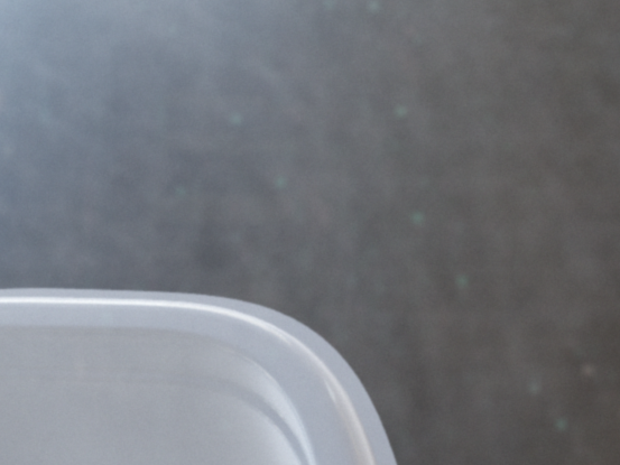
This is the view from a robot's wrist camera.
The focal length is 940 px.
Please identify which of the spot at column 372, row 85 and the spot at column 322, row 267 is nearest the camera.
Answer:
The spot at column 322, row 267.
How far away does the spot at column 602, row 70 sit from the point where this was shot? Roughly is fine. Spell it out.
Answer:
Eleven inches.
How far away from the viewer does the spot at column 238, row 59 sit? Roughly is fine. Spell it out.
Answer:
Twelve inches.
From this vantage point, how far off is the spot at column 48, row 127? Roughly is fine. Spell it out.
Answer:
Twelve inches.
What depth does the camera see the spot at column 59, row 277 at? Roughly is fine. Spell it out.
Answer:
Eleven inches.
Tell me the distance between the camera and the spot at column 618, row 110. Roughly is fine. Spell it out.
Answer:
Eleven inches.
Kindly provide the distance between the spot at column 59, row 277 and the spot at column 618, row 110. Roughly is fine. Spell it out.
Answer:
Seven inches.
